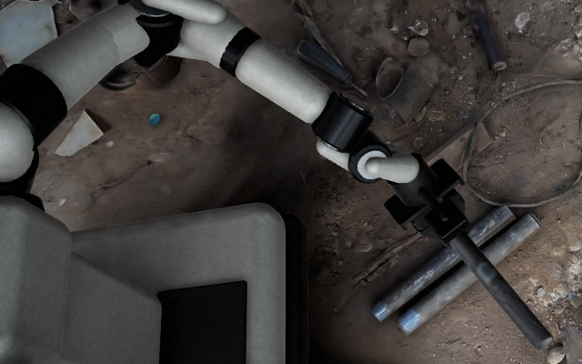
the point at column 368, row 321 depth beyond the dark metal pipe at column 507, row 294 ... 0.3 meters
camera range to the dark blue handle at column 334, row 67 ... 1.8 meters
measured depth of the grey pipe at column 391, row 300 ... 1.6 meters
